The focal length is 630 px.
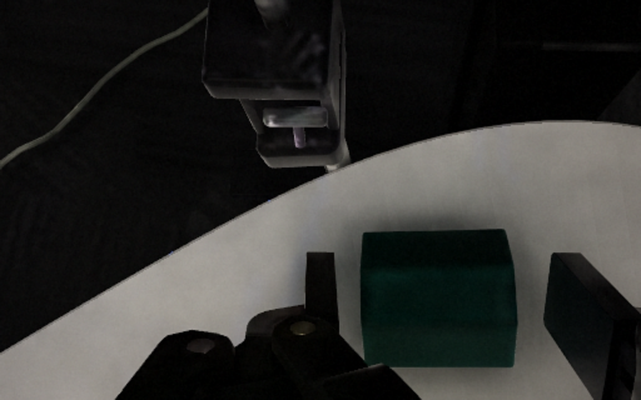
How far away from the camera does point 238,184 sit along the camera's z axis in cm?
88.2

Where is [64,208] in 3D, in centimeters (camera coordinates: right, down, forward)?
(-40.0, 1.3, 98.3)

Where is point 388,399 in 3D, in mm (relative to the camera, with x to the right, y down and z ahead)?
(10, 29, 92)

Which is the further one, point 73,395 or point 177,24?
point 177,24

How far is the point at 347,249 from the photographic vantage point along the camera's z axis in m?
0.21

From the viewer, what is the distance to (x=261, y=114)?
0.14 metres

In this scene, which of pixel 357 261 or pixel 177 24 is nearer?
pixel 357 261

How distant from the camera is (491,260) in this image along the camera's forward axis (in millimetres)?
164

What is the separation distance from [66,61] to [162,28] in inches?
6.63

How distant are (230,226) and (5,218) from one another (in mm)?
907

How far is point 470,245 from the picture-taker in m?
0.17

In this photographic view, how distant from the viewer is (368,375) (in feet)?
0.32

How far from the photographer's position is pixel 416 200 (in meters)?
0.21

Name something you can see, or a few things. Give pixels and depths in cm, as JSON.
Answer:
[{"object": "dark green block", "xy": [426, 273], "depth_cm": 16.5}]

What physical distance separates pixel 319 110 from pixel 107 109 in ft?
3.12

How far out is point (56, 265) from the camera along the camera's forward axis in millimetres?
964

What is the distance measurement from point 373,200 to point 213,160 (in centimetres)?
78.1
